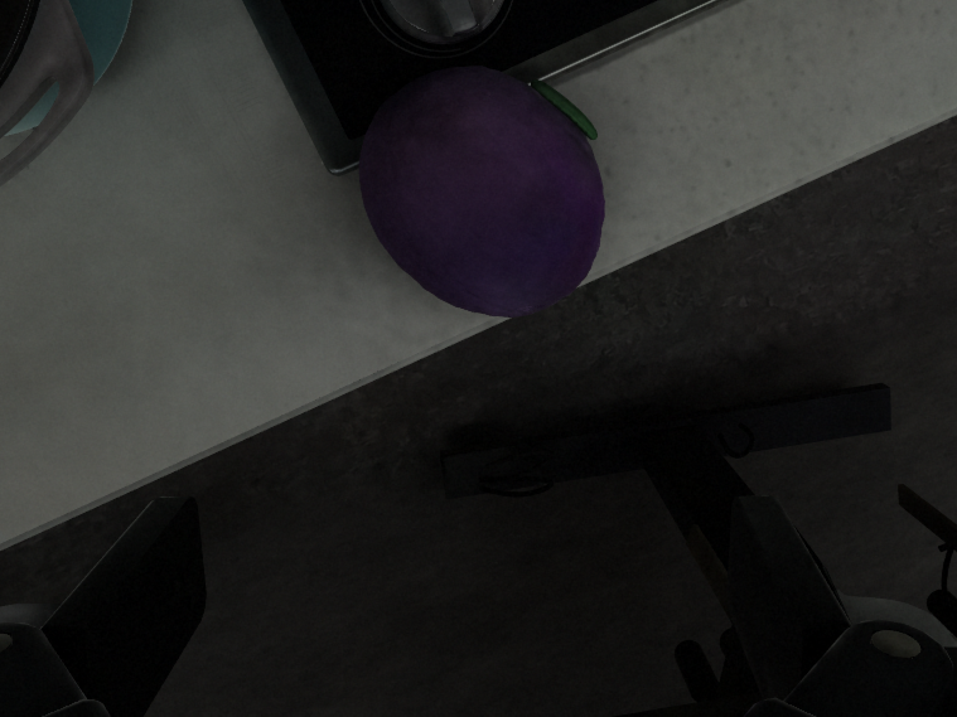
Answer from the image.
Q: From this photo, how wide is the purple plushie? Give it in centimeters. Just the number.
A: 7.4
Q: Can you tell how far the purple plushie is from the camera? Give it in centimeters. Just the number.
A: 24.1
